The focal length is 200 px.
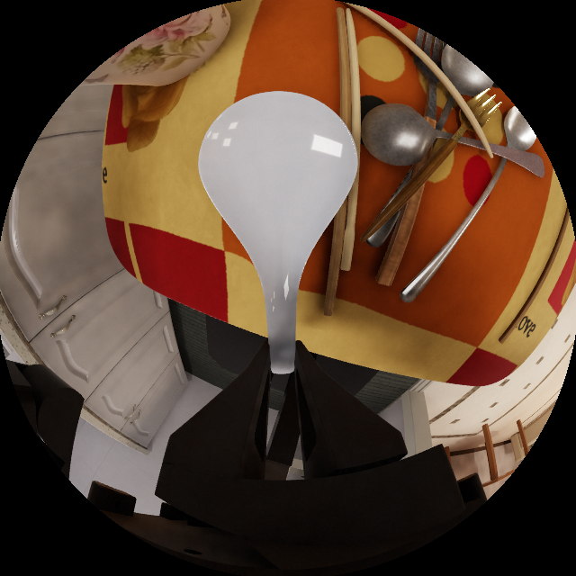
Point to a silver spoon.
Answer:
[384, 130]

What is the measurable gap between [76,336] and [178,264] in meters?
0.639

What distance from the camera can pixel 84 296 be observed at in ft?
1.310

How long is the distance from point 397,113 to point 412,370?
0.219m

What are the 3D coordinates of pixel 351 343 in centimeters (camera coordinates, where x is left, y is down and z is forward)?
(-5.7, 5.0, 16.9)

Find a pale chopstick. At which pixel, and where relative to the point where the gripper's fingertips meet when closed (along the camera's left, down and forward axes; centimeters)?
(355, 100), offset (-4.2, -14.3, -3.3)

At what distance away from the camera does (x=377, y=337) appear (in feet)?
0.522

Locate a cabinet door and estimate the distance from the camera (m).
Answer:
(139, 367), 0.748 m

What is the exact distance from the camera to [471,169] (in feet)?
0.249

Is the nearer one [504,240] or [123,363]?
[504,240]

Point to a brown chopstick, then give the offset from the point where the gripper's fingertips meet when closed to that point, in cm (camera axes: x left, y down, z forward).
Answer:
[506, 334], offset (-22.8, 1.4, 0.6)

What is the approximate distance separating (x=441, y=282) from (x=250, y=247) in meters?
0.138

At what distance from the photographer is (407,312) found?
14.1 cm

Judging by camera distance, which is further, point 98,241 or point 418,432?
point 418,432

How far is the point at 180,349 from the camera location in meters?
1.287

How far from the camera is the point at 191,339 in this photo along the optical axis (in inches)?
46.10

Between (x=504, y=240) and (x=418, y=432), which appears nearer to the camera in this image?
(x=504, y=240)

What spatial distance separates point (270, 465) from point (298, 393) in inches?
13.01

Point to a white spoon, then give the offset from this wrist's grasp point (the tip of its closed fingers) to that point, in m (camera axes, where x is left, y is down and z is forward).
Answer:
[309,159], offset (-0.011, -0.083, -0.043)

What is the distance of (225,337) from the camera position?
65.7 centimetres

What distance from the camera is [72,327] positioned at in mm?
359

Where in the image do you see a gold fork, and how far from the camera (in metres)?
[383, 216], 0.099 metres

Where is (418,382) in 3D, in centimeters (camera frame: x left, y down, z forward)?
(-73.6, 53.7, 88.2)
